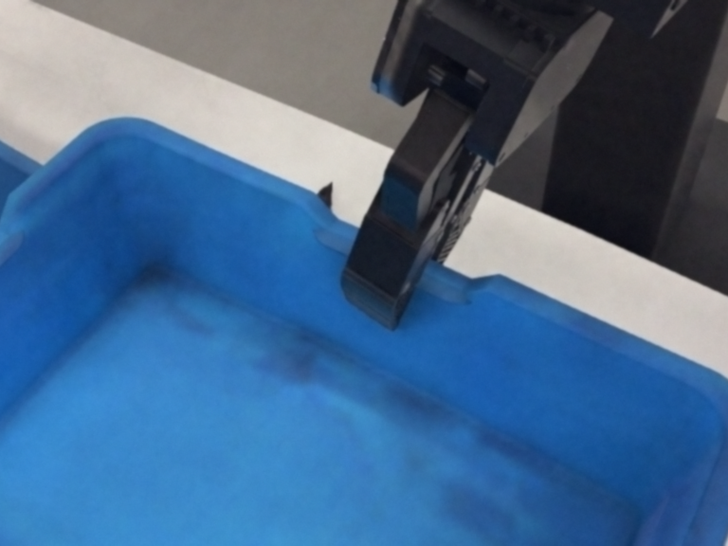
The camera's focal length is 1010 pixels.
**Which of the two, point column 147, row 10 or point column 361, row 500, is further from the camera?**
point column 147, row 10

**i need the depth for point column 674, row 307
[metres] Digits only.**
0.640

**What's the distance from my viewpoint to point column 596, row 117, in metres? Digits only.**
1.122

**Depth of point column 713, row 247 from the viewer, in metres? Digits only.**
1.297

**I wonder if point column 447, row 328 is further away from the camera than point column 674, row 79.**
no

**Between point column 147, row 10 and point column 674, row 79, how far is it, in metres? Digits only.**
1.342

